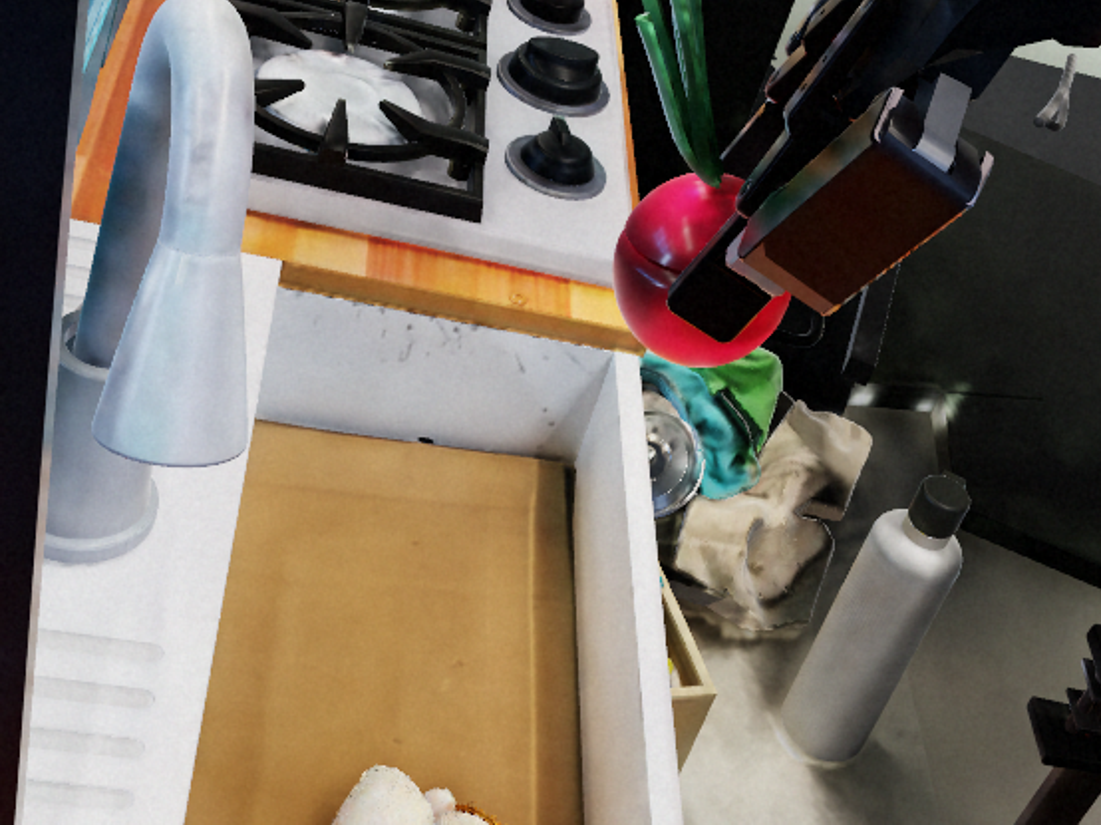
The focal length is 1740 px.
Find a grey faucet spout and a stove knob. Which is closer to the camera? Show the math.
Grey faucet spout: pixel (165, 350), depth ~ 42.4 cm
Stove knob: pixel (575, 74), depth ~ 87.3 cm
Compare the depths: 42.4 < 87.3
Closer: grey faucet spout
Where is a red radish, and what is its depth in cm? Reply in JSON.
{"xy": [664, 213], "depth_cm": 47.2}
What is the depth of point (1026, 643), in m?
1.542
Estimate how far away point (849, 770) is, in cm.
135.6
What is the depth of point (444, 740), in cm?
66.6
